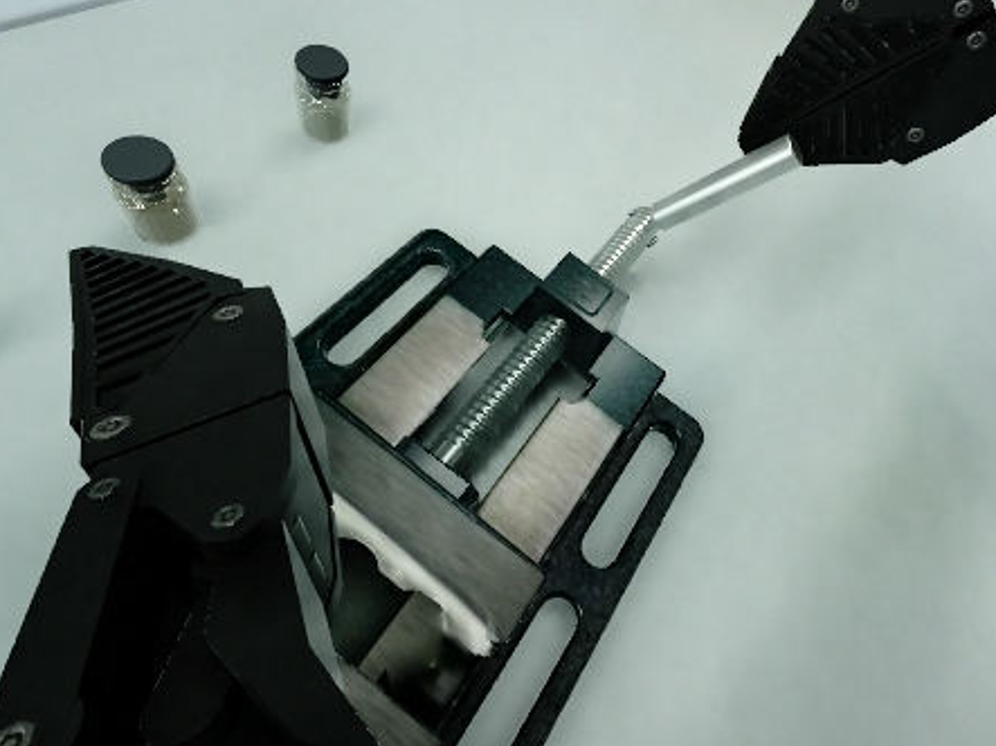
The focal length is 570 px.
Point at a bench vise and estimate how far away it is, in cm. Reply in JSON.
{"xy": [423, 526], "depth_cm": 13.9}
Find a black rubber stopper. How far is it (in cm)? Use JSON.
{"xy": [311, 66], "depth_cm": 21.3}
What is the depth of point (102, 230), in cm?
19.6
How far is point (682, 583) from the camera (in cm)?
19.7
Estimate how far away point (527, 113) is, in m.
0.284
